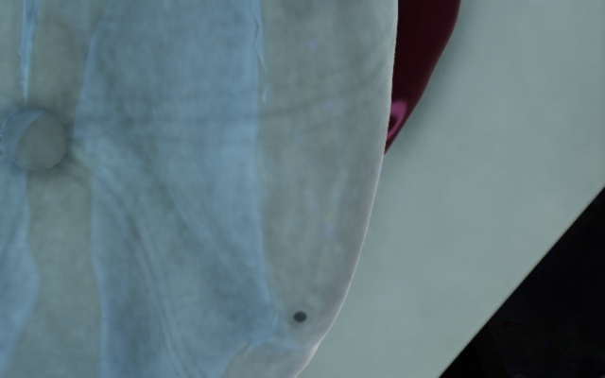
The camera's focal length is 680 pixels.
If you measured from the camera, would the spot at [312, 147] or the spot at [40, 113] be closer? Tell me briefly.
The spot at [312, 147].
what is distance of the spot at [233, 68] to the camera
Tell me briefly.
Roughly 4.7 inches.
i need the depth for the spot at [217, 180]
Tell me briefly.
Approximately 5.1 inches.
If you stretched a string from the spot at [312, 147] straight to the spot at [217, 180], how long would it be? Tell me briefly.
It comes to 0.8 inches.
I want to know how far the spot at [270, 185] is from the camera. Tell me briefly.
That's 4.9 inches.
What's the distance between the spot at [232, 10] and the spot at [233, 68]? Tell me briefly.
Around 0.4 inches, point to point.
